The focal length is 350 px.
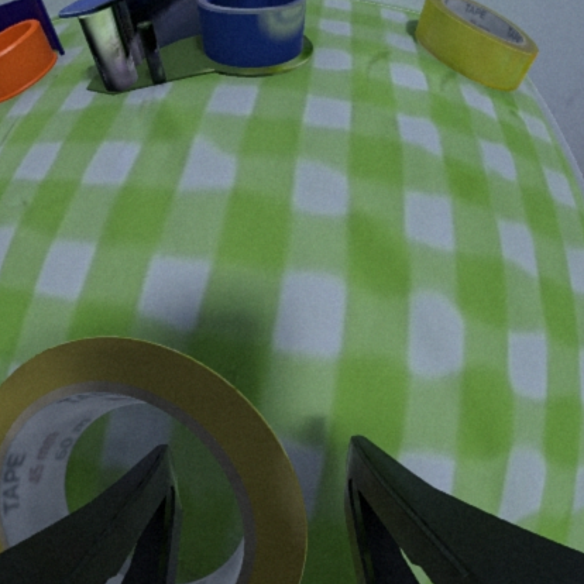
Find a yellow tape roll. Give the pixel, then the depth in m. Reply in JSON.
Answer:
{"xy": [72, 394], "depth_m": 0.079}

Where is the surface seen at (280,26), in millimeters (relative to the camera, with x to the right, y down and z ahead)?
(-2, -163, 171)

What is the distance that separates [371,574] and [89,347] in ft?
0.32

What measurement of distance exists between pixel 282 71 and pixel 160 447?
22.1cm

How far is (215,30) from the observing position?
0.565 feet

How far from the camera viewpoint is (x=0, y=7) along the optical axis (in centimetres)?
16.1

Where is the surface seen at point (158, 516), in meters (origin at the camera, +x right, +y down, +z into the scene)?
(-0.033, 0.059, 0.073)

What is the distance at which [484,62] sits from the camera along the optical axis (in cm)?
20.6

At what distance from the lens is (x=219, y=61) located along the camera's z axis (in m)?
0.20

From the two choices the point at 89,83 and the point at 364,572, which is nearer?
the point at 364,572

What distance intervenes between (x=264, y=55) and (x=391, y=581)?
258 millimetres

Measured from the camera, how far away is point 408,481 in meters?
0.06

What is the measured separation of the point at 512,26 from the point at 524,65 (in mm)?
65

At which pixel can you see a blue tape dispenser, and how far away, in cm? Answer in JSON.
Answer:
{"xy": [237, 0], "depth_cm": 19.3}

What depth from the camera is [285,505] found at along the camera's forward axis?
2.95 inches

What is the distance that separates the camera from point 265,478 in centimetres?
7.7

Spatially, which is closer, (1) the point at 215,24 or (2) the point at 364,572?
(2) the point at 364,572

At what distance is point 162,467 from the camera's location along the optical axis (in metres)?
0.07

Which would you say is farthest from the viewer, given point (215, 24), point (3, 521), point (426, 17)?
point (426, 17)
